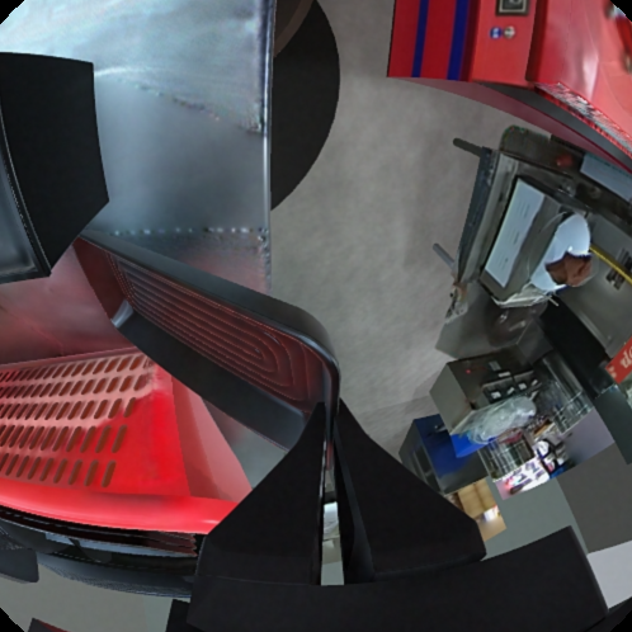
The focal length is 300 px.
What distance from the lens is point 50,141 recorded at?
75 mm

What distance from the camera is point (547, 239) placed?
2.309 ft

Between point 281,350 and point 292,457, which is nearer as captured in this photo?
point 292,457

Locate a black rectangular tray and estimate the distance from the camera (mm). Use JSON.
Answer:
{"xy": [256, 367], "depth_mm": 141}

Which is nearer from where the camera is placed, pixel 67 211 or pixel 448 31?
pixel 67 211

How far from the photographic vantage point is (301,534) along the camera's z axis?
0.041 meters

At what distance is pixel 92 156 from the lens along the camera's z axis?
4.65 inches

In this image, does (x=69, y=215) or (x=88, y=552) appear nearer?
(x=69, y=215)

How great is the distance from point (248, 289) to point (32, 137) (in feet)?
0.375

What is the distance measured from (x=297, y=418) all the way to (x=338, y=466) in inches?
2.29

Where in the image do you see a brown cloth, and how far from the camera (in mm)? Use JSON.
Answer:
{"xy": [571, 268], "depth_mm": 670}

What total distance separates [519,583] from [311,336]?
0.224 ft

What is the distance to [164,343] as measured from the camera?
19.0 cm

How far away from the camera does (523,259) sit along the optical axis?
0.816 meters

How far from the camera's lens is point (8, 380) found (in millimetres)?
176

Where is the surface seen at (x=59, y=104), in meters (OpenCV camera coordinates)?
(-0.118, -0.096, 0.074)

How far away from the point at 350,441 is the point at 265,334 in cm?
5.8

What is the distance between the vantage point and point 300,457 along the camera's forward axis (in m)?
0.068

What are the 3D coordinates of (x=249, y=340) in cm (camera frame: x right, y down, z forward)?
(-2.9, 1.1, 12.6)
